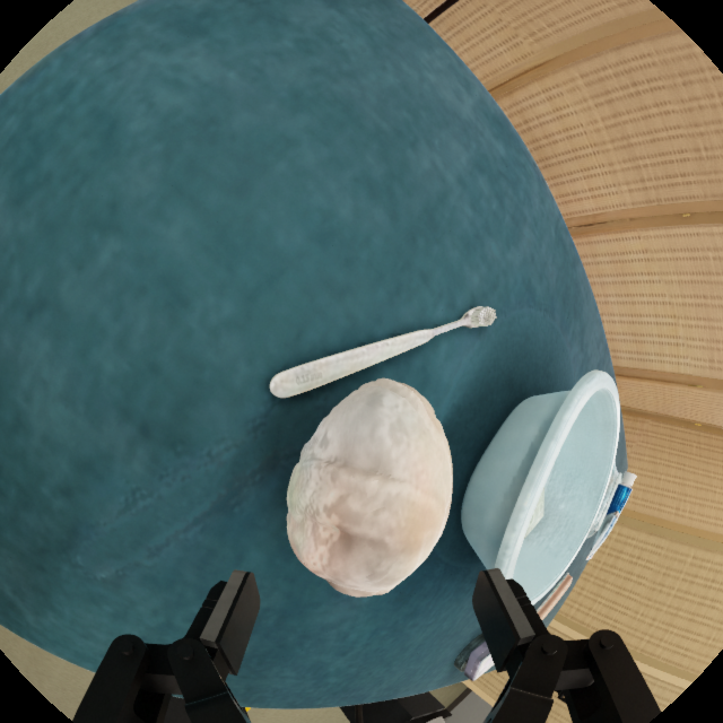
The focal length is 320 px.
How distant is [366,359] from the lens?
0.19m

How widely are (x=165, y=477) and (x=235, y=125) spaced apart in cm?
20.8

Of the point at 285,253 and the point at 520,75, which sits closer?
the point at 285,253

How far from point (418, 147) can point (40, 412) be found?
311 millimetres

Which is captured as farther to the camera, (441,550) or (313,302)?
(441,550)

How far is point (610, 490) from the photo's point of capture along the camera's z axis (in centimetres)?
46.4

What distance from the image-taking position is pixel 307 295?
180mm

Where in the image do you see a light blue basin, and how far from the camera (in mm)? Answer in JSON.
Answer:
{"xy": [502, 482], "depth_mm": 224}

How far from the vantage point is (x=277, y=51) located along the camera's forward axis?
14.5cm

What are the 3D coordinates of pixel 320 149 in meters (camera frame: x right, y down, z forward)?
(-0.027, -0.137, 0.173)

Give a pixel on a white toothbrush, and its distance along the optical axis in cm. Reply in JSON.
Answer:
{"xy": [306, 382], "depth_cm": 17.5}

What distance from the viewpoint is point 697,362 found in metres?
0.57

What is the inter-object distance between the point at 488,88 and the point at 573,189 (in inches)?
15.85

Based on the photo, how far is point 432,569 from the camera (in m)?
0.26

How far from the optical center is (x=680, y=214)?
1.610 feet

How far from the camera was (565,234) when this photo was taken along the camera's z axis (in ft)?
1.13

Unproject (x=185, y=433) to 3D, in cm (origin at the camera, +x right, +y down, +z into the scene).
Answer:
(-9.5, 3.9, 15.1)

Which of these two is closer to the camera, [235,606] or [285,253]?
[235,606]

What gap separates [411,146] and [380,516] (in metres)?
0.25
